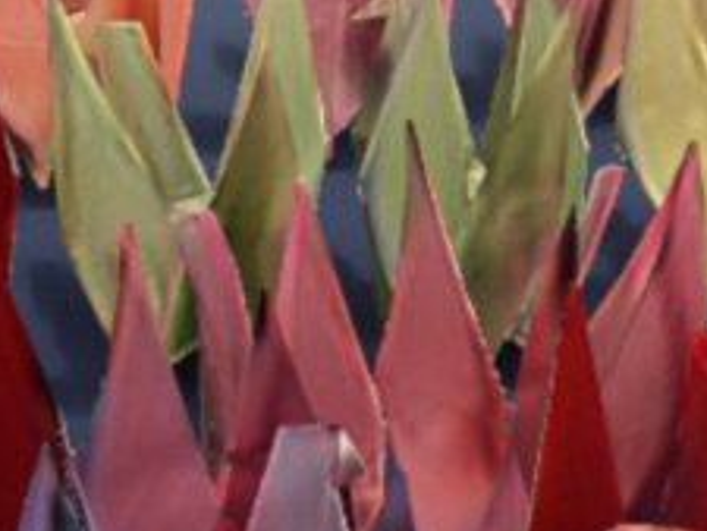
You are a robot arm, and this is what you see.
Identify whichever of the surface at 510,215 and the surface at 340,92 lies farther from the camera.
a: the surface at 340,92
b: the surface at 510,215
a
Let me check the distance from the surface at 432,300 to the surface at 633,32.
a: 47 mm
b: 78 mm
b
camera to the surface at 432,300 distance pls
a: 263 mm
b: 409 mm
a
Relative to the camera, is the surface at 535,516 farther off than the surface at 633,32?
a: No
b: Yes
a
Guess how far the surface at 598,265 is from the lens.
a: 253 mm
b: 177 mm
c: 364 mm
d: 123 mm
c
